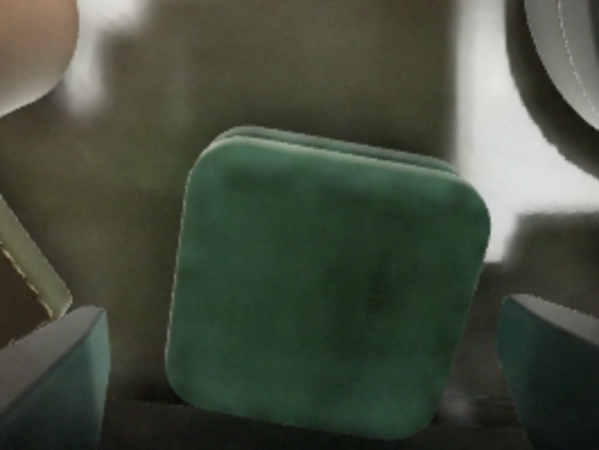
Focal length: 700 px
### Can you tell me whether pixel x=55, y=349 or pixel x=405, y=405 is closer to the camera? Use a full sentence.
Of pixel x=55, y=349 and pixel x=405, y=405, nearest the camera position is pixel x=55, y=349.

### What's the camera depth reading for the green compact @ x=322, y=286? (Unit: metres) Use a full sentence.
Along the camera's viewing axis, the green compact @ x=322, y=286 is 0.118 m out.

### Where along the depth axis is pixel x=299, y=5, counting from the camera? (Unit: metres) Use a full sentence.
Judging by eye, pixel x=299, y=5 is 0.123 m from the camera.

### What is the depth value of pixel x=351, y=322? (Unit: metres) Use a full sentence.
The picture puts pixel x=351, y=322 at a depth of 0.121 m.

### For this image, determine the depth of pixel x=349, y=220. (Unit: metres) Use a full sentence.
Pixel x=349, y=220 has a depth from the camera of 0.114 m.

### I'd like the distance from the camera to pixel x=181, y=148. (Unit: metres) Use a full sentence.
The camera sees pixel x=181, y=148 at a depth of 0.133 m.

### Give me the range from the camera to pixel x=446, y=367. (Unit: metres) Use a full sentence.
The picture puts pixel x=446, y=367 at a depth of 0.124 m.

